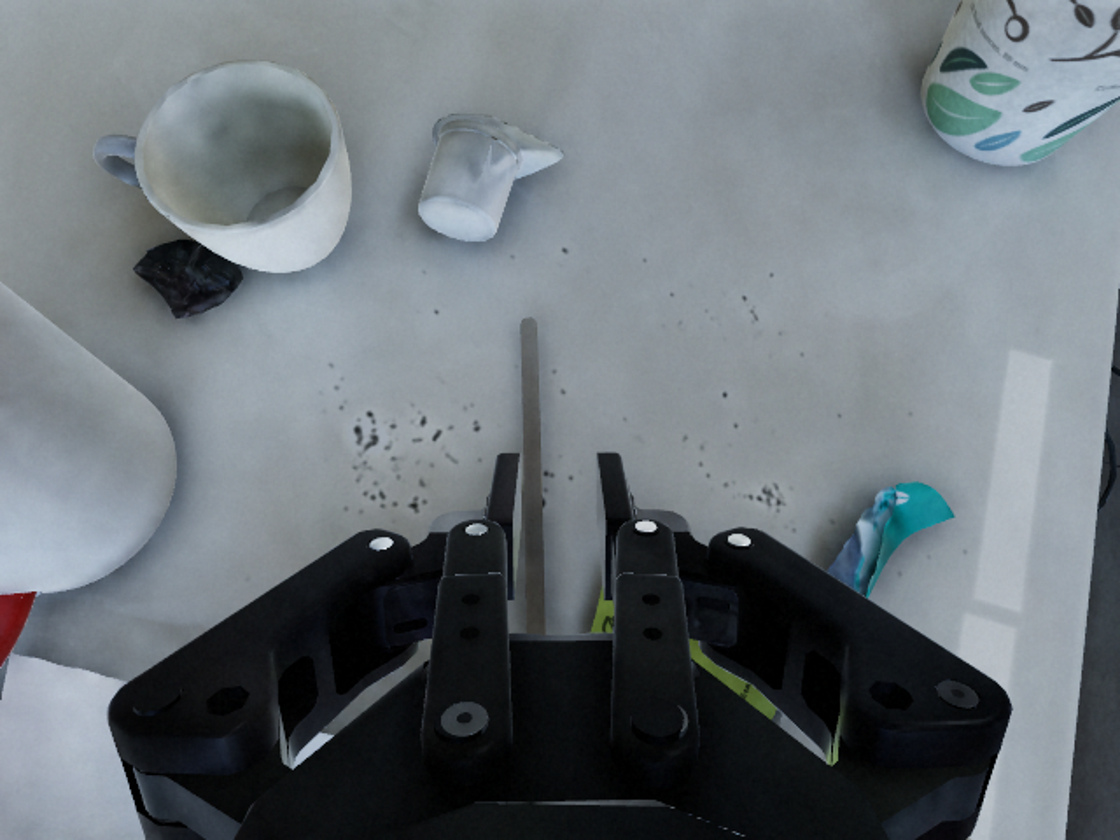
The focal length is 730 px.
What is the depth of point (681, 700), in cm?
10.0
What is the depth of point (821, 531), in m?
0.24
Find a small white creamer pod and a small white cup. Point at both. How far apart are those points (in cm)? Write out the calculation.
Small white creamer pod: pixel (475, 214), depth: about 24.8 cm
Small white cup: pixel (231, 142), depth: about 25.4 cm
Difference in the image plane: about 8.9 cm
Depth difference = 25.4 - 24.8 = 0.6 cm
Distance = sqrt(difference in the image plane^2 + depth difference^2) = sqrt(8.9^2 + 0.6^2) = 8.9 cm
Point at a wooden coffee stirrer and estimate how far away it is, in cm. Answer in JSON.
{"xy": [534, 511], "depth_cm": 23.7}
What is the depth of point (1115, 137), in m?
0.28
